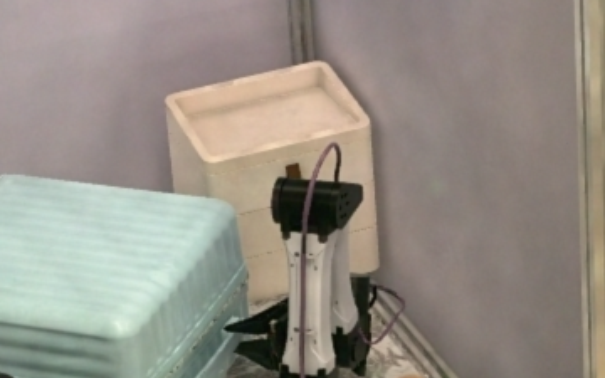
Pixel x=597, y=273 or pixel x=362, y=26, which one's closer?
pixel x=597, y=273
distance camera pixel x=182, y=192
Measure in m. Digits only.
4.03
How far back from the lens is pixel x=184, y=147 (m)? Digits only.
3.96
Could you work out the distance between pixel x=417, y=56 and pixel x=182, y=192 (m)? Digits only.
0.51
